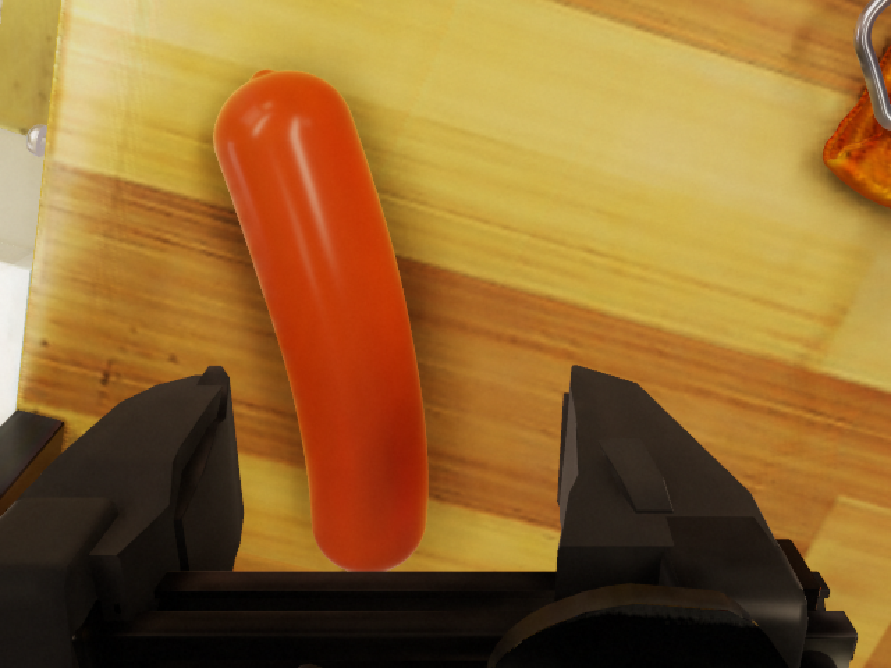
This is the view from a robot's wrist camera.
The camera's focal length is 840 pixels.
Query: How far do the arm's fingertips sit from the red sausage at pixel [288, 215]?
Result: Approximately 5.1 cm.
Query: Along the approach direction, how far is the metal pot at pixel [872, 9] past the fingertips?
Result: Approximately 4.8 cm.
Query: For the TCP to reach point [144, 103], what translation is needed in the TCP frame?
Result: Left: 5.6 cm, up: 4.4 cm, forward: 6.5 cm.
Query: What's the camera depth reading for point [415, 480]?
Result: Approximately 18.2 cm.
Query: To line the hand up with the metal pot, how far left or right, and how far up or down?
Result: Right: 8.4 cm, up: 6.3 cm.
